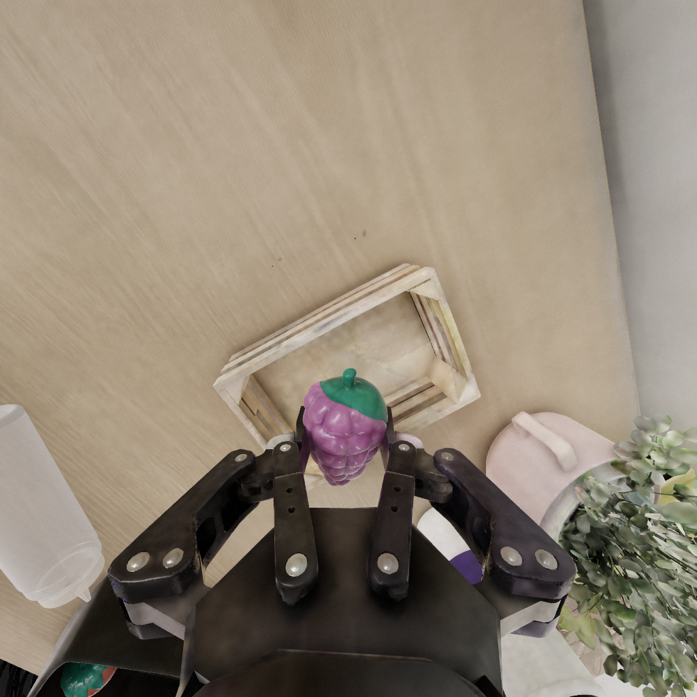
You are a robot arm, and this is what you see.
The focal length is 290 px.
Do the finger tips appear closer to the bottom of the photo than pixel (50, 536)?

no

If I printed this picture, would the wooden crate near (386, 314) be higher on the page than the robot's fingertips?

yes

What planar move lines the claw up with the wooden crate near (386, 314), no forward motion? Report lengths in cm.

3.5 centimetres to the right; 4.9 centimetres up

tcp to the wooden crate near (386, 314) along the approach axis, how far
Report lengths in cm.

8.4 centimetres

